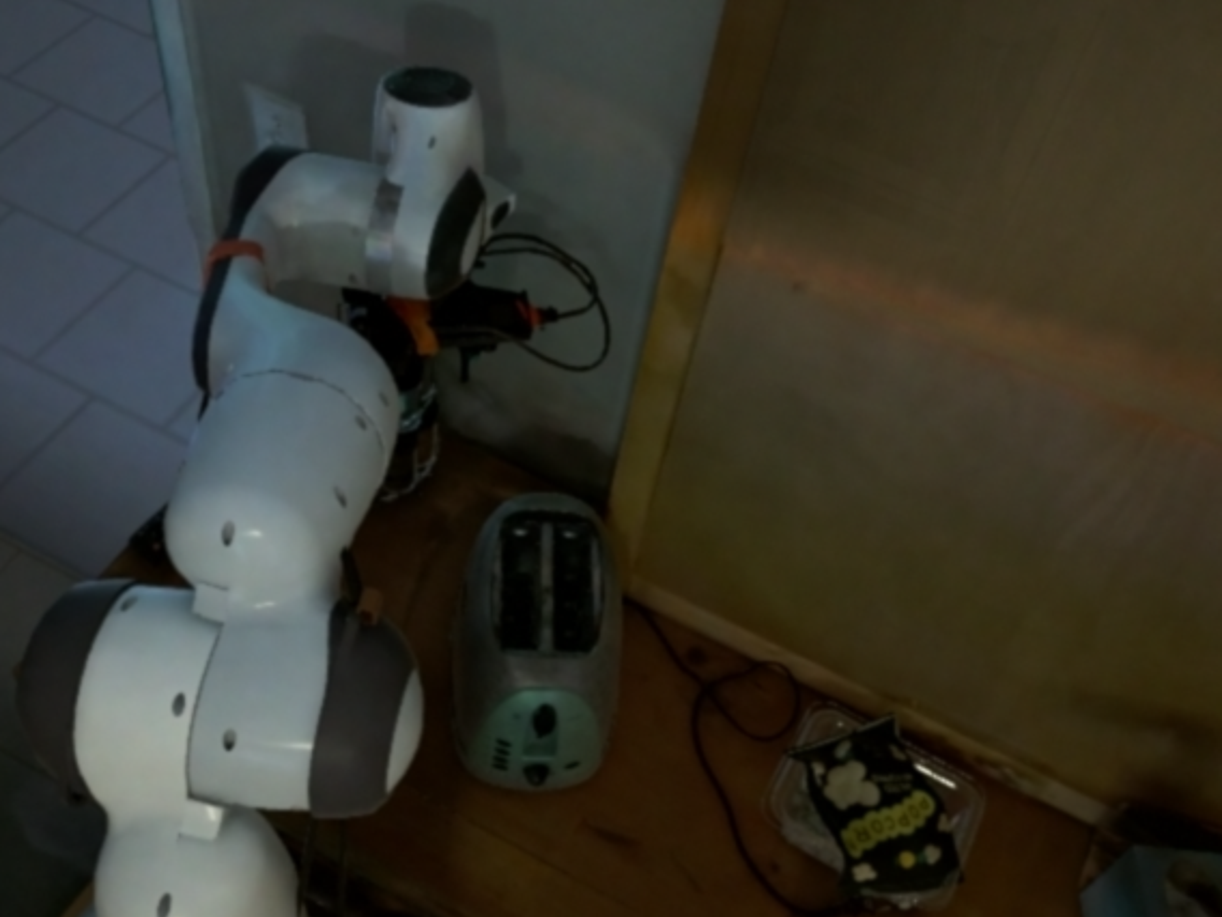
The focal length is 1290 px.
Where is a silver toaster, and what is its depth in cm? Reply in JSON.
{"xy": [549, 614], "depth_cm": 123.6}
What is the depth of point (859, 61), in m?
0.933
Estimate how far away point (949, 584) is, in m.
1.223
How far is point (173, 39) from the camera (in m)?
1.348
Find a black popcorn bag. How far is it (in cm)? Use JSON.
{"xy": [861, 767], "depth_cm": 125.2}
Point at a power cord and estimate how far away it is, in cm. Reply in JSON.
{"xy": [844, 909], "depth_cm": 125.2}
